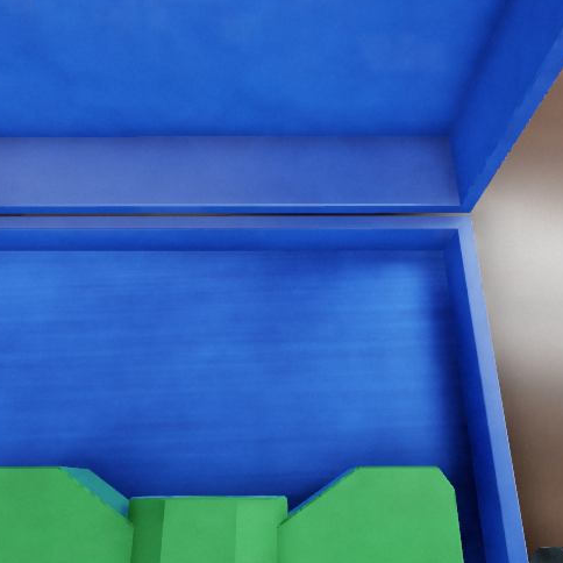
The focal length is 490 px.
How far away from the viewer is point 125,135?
0.10m

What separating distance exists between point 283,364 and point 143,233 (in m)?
0.04

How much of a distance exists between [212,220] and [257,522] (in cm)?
5.3

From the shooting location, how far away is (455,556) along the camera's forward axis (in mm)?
64

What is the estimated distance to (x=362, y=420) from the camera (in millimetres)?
87

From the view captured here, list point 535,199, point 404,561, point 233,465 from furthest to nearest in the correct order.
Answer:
1. point 535,199
2. point 233,465
3. point 404,561

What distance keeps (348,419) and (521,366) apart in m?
0.04

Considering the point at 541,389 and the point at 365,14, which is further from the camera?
the point at 541,389

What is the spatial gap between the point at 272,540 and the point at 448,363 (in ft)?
0.15

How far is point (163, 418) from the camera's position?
0.288 ft

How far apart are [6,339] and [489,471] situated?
8.9cm

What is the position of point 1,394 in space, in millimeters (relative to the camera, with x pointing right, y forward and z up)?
(-51, 89, -21)

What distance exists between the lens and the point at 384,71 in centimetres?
8.3

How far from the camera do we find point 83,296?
0.10 metres

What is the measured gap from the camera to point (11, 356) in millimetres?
92

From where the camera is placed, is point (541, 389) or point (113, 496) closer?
point (113, 496)

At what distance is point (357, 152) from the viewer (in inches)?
3.77

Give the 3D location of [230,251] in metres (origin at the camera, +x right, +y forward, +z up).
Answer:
(-0.010, 0.100, 0.006)

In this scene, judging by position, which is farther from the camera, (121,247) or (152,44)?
(121,247)

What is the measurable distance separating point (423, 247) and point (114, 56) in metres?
0.07

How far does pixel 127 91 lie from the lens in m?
0.09

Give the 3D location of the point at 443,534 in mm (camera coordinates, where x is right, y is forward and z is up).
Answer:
(22, 65, -34)

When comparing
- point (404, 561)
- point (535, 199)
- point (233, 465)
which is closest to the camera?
point (404, 561)
